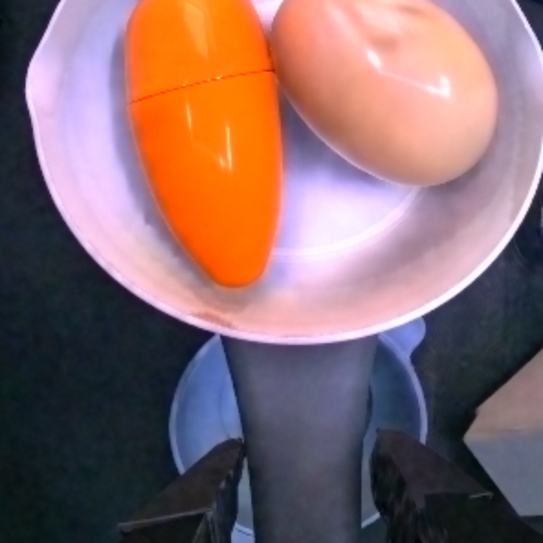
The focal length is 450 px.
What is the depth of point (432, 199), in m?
0.113
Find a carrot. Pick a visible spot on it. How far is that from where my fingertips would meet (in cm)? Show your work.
Where the fingertips would meet: at (307, 454), depth ≈ 9.0 cm
Carrot: at (178, 70), depth ≈ 8.4 cm
Forward = object depth - fingertip depth = 8.4 - 9.0 = -0.6 cm
Right of the fingertips ≈ -2.6 cm
Down from the fingertips ≈ -8.0 cm
Straight-line distance = sqrt(forward^2 + right^2 + down^2) = sqrt((-0.6)^2 + (-2.6)^2 + (-8.0)^2) = 8.4 cm
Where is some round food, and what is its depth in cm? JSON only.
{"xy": [422, 123], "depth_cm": 8.1}
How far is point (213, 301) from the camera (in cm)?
9.7
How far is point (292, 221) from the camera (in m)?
0.115
